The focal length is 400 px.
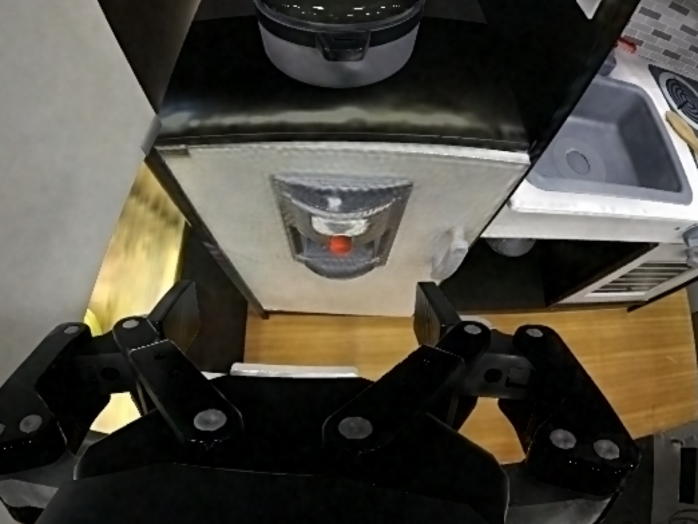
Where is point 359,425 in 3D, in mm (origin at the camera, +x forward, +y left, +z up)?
(66, -2, -29)

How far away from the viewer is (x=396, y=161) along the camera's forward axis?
27.6 centimetres

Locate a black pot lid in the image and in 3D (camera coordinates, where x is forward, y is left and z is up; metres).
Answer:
(368,0), at (0.206, -0.014, 0.159)

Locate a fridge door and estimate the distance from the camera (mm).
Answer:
(288,207), 341 mm

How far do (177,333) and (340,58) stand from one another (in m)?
0.178

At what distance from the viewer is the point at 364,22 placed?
211 millimetres

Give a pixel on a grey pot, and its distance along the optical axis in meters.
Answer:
(365,59), 0.240 meters

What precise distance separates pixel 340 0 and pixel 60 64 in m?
0.162

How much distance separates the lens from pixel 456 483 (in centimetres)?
6.0

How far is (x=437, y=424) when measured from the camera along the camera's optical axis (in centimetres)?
7.5

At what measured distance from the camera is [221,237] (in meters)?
0.418

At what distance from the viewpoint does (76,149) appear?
0.168 meters

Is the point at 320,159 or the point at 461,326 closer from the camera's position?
the point at 461,326

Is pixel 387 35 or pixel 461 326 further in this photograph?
pixel 387 35

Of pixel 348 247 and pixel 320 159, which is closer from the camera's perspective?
pixel 320 159

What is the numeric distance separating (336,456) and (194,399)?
0.029m

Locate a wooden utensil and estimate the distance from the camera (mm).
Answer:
(674,120), 385 mm

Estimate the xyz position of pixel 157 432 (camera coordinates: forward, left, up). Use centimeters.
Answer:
(6.7, 3.7, -3.4)

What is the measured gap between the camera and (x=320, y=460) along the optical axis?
0.065 meters

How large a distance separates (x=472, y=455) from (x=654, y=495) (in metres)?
1.590

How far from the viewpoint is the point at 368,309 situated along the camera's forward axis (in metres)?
0.696
